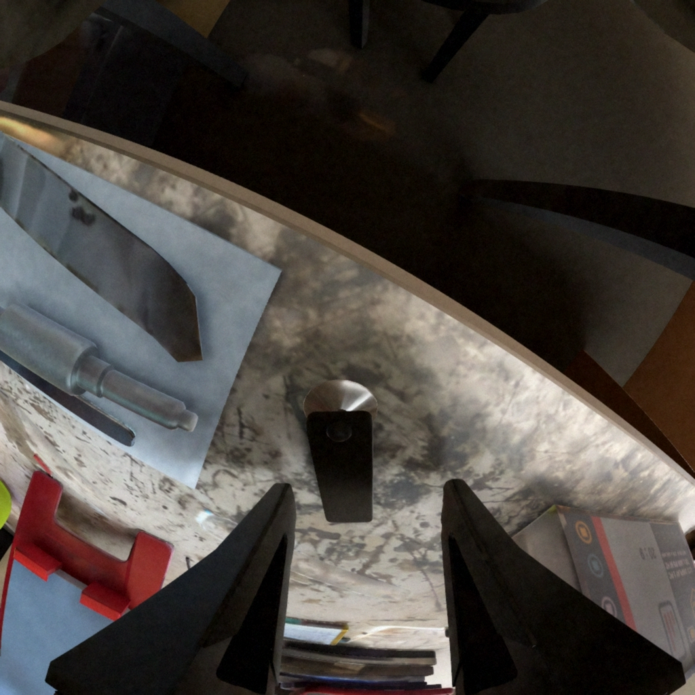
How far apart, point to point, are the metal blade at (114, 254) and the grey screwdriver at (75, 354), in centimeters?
2.9 cm.
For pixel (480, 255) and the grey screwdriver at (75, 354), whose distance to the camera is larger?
Pixel (480, 255).
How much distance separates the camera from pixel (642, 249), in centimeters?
21.4 cm.
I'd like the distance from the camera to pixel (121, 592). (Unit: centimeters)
11.8 cm.
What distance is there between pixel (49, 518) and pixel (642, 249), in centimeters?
47.3 cm.
